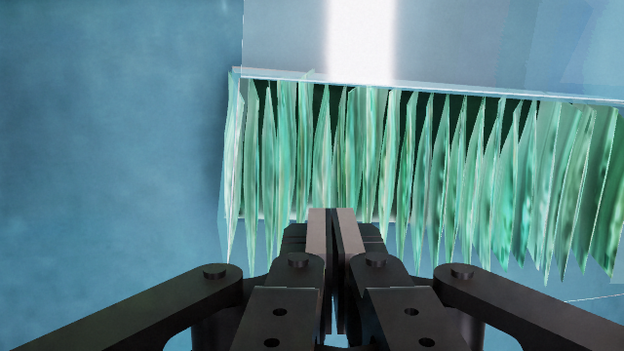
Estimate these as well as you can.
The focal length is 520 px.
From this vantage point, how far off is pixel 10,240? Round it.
30 cm or so.
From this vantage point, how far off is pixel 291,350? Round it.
8 cm or so.
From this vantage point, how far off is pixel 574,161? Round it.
28 cm or so.
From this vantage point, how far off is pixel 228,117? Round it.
27 cm or so.
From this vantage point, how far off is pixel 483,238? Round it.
29 cm or so.
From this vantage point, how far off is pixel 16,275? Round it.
31 cm or so.
